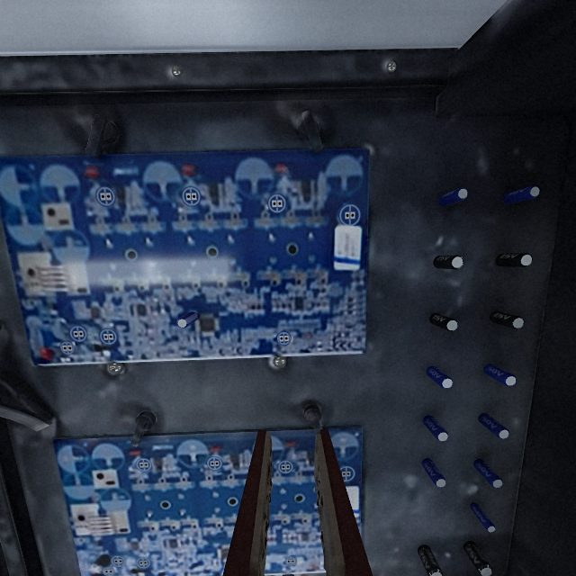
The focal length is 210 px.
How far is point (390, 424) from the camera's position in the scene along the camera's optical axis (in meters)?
0.112

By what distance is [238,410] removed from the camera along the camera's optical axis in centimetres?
10.9

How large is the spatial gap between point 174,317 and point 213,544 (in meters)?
0.135

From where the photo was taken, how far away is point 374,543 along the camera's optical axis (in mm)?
123

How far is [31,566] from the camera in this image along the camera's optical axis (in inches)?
4.59

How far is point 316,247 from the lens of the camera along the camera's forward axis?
0.097m

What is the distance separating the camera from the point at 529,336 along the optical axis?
0.106 metres

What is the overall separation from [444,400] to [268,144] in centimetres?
15.5

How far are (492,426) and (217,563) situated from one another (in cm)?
17.1

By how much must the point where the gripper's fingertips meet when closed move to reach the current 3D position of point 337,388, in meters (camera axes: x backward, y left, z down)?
(-0.016, -0.023, -0.021)

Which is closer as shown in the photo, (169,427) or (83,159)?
(83,159)

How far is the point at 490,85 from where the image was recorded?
0.074 meters

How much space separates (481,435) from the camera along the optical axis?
0.114 meters

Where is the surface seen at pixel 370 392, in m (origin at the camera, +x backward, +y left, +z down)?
(-0.109, -0.043, 0.055)

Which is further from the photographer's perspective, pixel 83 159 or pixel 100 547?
pixel 100 547

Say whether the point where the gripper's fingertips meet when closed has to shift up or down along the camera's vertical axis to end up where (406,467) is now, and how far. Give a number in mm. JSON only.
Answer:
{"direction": "down", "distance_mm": 26}

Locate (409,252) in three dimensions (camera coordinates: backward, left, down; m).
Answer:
(-0.099, -0.058, -0.017)

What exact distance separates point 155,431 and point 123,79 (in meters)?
0.161

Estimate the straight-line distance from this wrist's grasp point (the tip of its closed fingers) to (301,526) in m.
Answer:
0.067

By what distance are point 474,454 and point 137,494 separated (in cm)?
18.7

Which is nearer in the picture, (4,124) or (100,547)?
(4,124)

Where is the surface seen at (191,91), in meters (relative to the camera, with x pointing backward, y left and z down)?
(-0.083, 0.039, -0.079)

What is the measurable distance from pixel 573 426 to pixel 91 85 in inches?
9.92

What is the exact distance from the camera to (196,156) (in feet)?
0.296

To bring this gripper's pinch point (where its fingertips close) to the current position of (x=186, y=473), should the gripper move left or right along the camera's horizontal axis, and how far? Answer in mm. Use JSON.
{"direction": "left", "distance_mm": 57}
